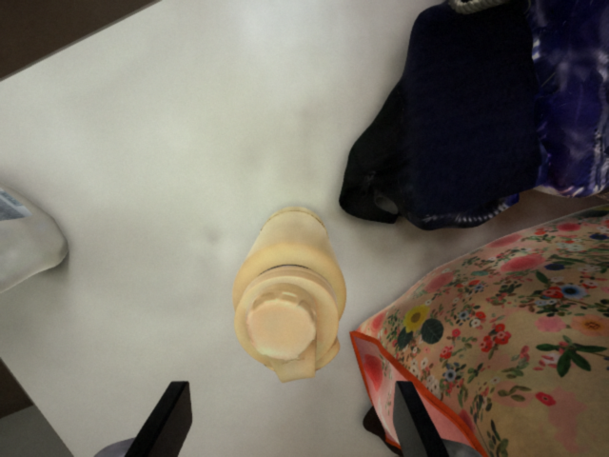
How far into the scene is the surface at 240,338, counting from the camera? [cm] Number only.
20.1
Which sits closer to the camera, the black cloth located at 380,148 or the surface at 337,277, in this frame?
surface at 337,277
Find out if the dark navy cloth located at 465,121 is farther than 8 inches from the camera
Yes.
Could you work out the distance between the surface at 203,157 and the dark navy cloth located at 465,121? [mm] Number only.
314
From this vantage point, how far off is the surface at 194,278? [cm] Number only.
44.0
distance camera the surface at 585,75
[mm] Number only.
265
